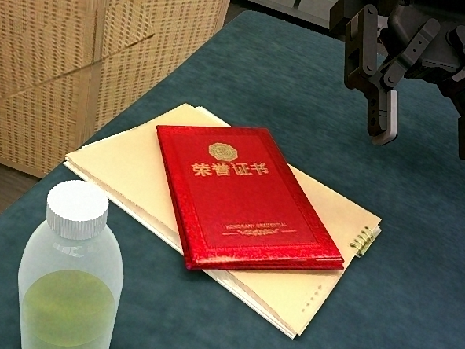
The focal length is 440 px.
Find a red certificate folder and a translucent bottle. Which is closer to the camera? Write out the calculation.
Red certificate folder: at (258, 192), depth ≈ 48.2 cm
Translucent bottle: at (78, 285), depth ≈ 23.0 cm
Comparison: 23.0 < 48.2
Answer: translucent bottle
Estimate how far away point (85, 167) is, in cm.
47.1
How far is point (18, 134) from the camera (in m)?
1.441
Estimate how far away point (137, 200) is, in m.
0.446
